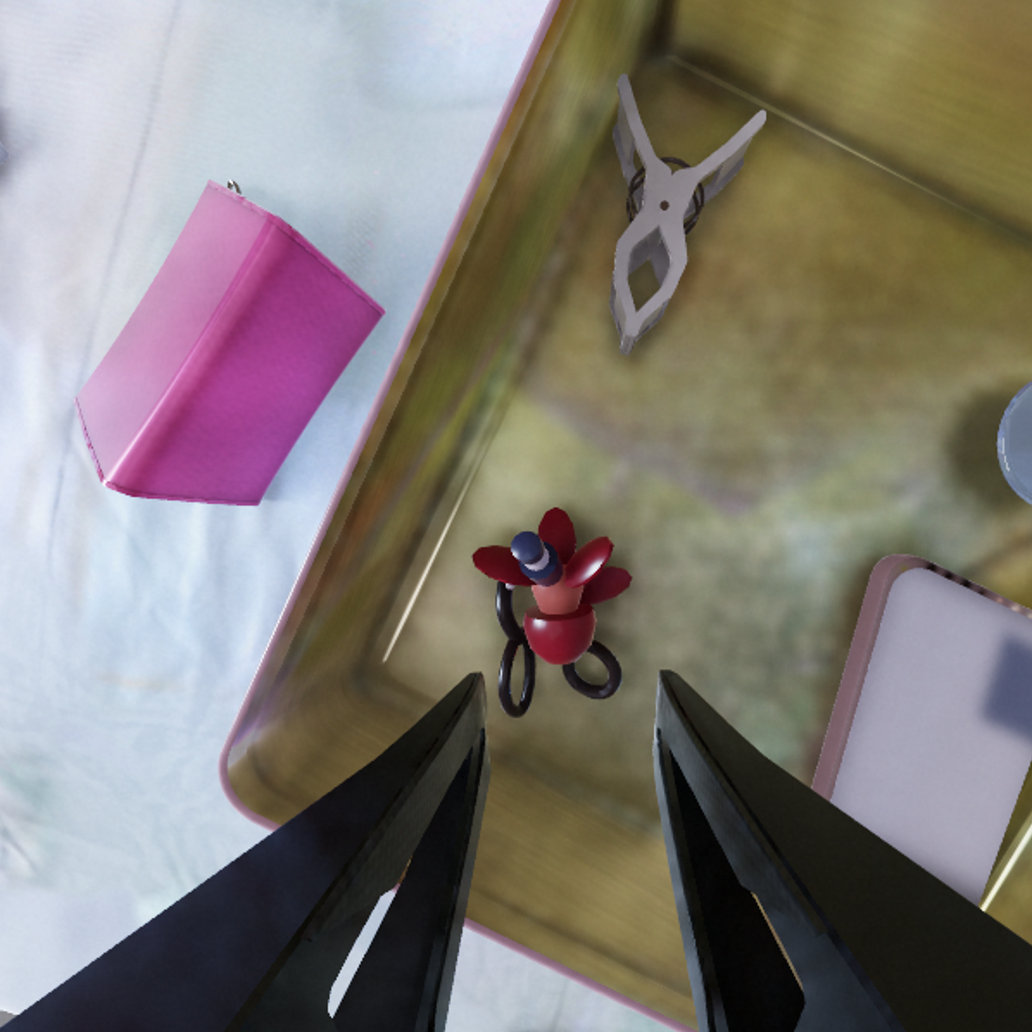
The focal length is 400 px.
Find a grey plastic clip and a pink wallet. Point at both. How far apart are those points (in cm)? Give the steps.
Grey plastic clip: at (649, 242), depth ~ 15.2 cm
Pink wallet: at (213, 358), depth ~ 11.9 cm
Offset across the image ~ 14.8 cm
Depth offset = 15.2 - 11.9 = 3.3 cm
Straight-line distance = sqrt(offset across the image**2 + depth offset**2) = sqrt(14.8**2 + 3.3**2) = 15.2 cm
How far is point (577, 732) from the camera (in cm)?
16.9
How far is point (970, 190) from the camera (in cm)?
14.9
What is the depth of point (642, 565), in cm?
16.4
